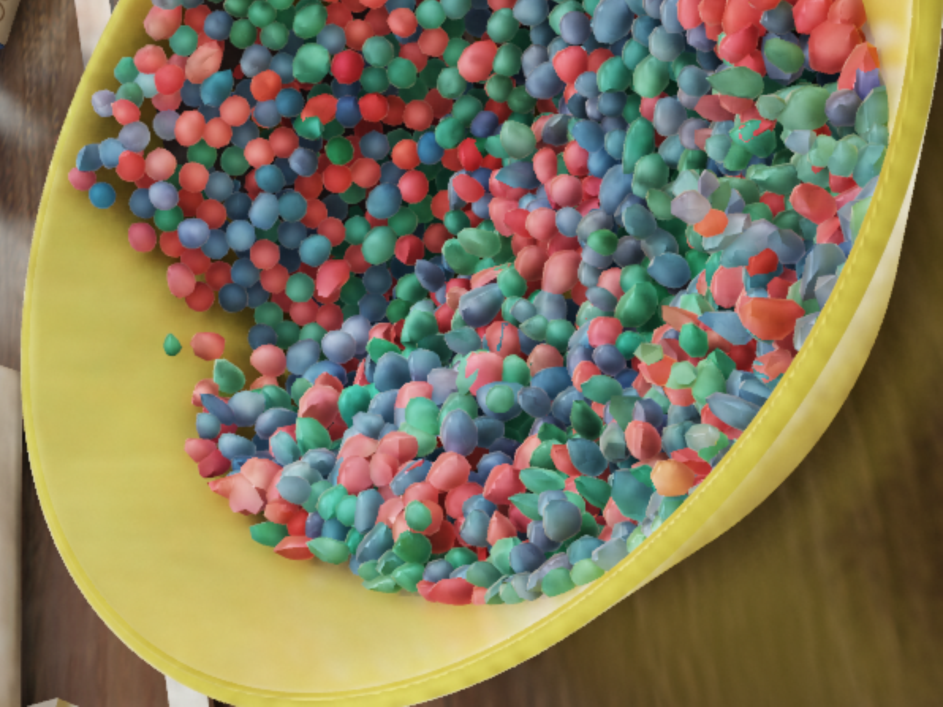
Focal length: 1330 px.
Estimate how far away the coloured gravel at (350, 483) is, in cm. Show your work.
True span ≈ 2.8 cm
Endpoints: (309, 559), (384, 423)
Span in the image = √((384 − 309)² + (559 − 423)²) = 155 px
Distance = focal length × true span ÷ span in the image = 1330 × 2.8 ÷ 155 = 24.0 cm
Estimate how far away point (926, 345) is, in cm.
20.5
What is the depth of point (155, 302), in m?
0.269
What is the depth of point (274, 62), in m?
0.267
